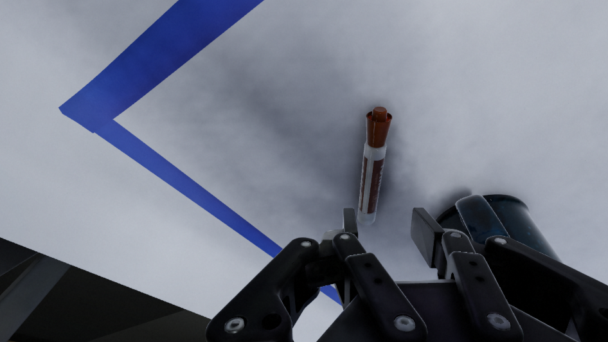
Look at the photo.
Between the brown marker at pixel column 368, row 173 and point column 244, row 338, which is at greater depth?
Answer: The brown marker at pixel column 368, row 173.
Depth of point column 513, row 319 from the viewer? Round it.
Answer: 0.06 metres.
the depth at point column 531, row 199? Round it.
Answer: 0.22 metres.
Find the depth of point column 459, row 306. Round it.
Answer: 0.07 metres.
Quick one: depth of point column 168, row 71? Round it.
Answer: 0.19 metres.
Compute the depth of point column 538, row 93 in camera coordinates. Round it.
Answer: 0.16 metres.
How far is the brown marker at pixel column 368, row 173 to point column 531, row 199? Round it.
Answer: 0.18 metres.
